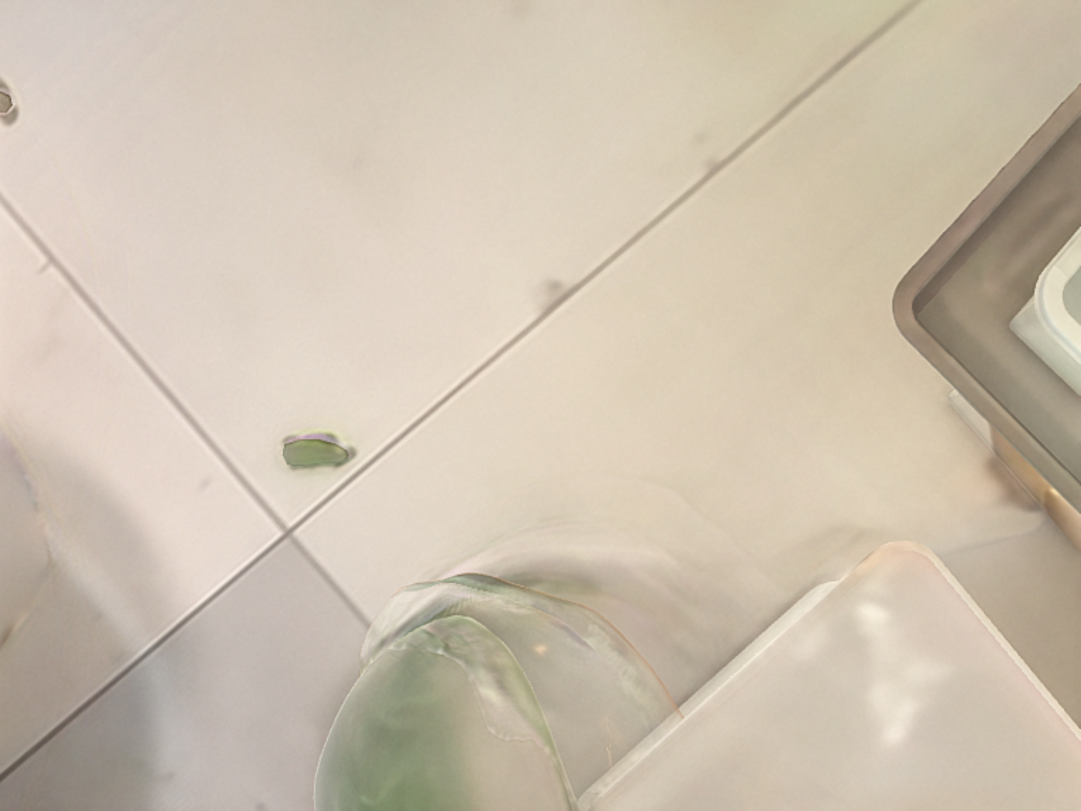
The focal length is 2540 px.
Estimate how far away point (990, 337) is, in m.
1.750
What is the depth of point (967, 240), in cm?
175.1
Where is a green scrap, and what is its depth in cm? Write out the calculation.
Location: (307, 454)
Endpoints: (283, 452), (347, 452)
Size in the image = 347 - 283 = 64 px
Physical size ~ 4.5 cm
Distance = focal length * physical size / size in the image = 2540 * 4.5 / 64 = 178.6 cm
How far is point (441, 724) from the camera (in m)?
1.658
